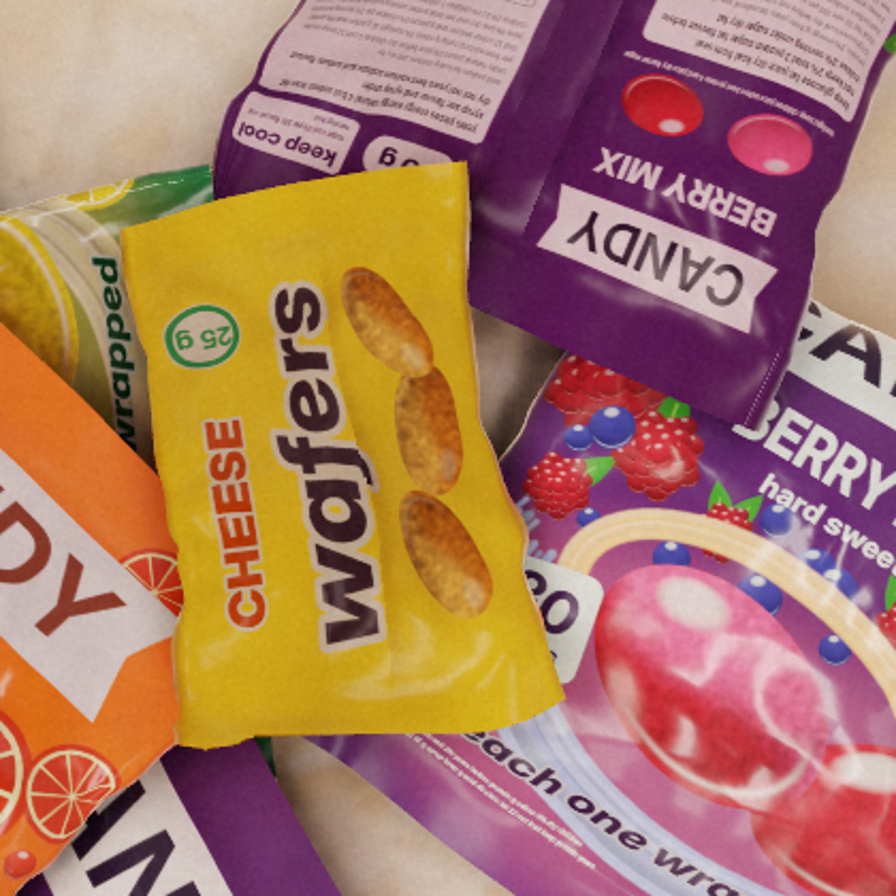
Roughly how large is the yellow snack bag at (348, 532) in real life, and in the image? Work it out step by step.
Real size: about 11.1 cm
Edge pixels: (310, 181), (371, 733)
Size in pixels = sqrt((371 - 310)^2 + (733 - 181)^2) = 555 px
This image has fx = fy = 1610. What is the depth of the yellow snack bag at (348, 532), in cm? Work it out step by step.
Distance from the camera = focal length * real size / size in pixels = 1610 * 11.1 / 555 = 32.2 cm
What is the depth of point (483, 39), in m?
0.32
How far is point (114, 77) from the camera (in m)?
0.36
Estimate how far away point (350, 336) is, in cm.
30.9
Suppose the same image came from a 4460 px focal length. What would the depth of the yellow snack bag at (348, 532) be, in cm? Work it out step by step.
Distance from the camera = focal length * real size / size in pixels = 4460 * 11.1 / 555 = 89.2 cm
